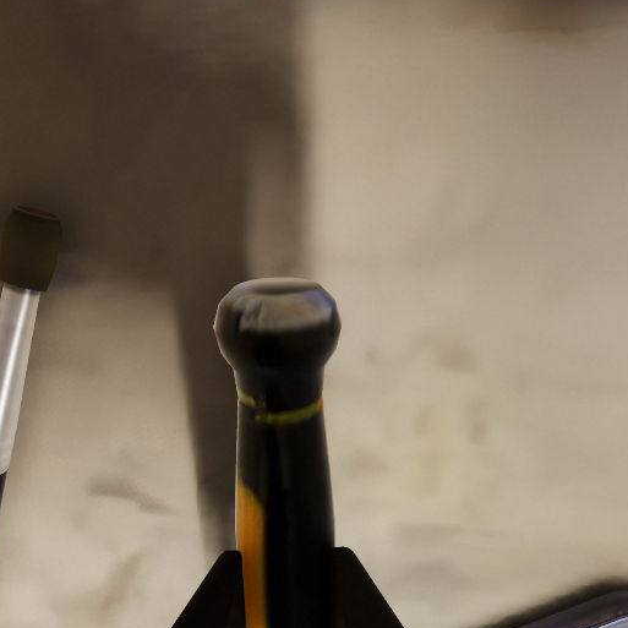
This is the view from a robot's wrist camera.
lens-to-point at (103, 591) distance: 167 mm
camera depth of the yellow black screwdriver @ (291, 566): 94 mm
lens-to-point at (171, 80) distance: 137 mm
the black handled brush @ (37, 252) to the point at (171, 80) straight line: 46 mm
